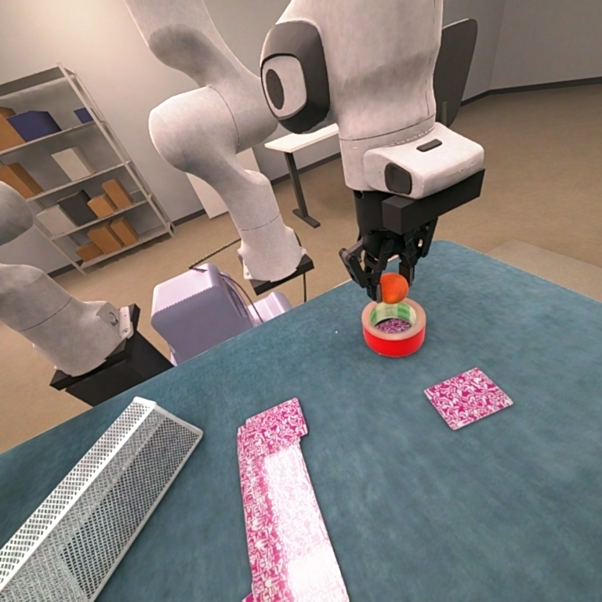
Input: please estimate depth for pixel (x=106, y=579)
Answer in metres.
Output: From the lens, pixel (x=106, y=579) is about 0.291 m away.
Input: please estimate depth for pixel (x=161, y=119)
Answer in metres.
Output: From the lens, pixel (x=161, y=119) is about 0.388 m away.
Input: please estimate depth for the pink spread cards at (x=289, y=534)
Answer in metres.
Output: From the lens, the pink spread cards at (x=289, y=534) is about 0.280 m away.
Input: please estimate depth for the white mesh holder at (x=51, y=553)
Answer in metres.
Output: From the lens, the white mesh holder at (x=51, y=553) is about 0.242 m away.
Input: please estimate depth for the red tape roll at (x=405, y=307)
Answer in metres.
Output: From the lens, the red tape roll at (x=405, y=307) is about 0.433 m away.
